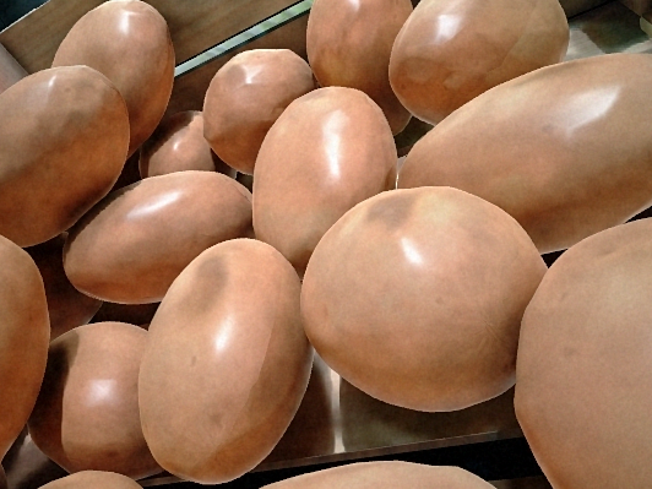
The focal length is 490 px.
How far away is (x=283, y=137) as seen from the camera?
0.622ft

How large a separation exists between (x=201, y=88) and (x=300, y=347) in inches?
8.31

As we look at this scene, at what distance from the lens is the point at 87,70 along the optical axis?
0.192 meters

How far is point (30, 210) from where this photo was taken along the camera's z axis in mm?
188

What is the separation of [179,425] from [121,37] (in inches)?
7.39

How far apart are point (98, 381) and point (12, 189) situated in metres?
0.083

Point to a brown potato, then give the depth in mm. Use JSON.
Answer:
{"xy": [413, 327], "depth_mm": 85}

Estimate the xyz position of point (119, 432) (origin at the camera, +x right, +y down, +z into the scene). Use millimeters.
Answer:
(-62, 56, 146)

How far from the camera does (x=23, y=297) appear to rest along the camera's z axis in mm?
141

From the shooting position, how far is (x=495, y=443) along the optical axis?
0.158 meters

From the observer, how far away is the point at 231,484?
192 mm

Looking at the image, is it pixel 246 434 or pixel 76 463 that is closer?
pixel 246 434

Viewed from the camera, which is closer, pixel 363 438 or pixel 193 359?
pixel 193 359

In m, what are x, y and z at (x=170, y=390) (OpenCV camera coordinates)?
(-0.036, 0.034, 0.113)

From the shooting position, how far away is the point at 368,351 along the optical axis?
0.303 ft

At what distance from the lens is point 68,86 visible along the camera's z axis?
182 millimetres

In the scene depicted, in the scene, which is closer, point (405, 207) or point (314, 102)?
point (405, 207)

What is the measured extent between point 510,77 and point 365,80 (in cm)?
6.2
